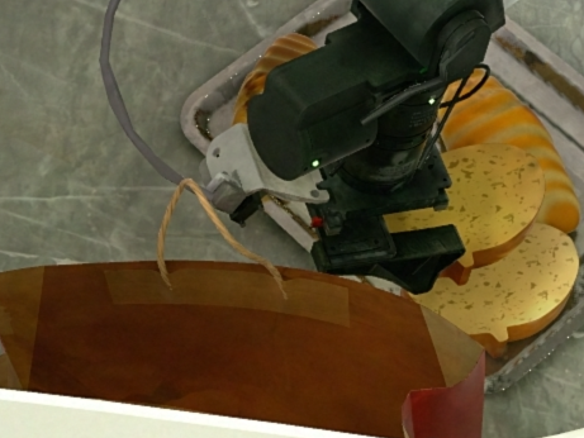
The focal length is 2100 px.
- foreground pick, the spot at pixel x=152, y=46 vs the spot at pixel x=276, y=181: the spot at pixel x=276, y=181
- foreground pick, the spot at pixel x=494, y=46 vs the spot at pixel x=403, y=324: the spot at pixel x=403, y=324
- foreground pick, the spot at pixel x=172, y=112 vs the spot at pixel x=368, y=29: the spot at pixel x=368, y=29
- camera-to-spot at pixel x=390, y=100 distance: 126 cm
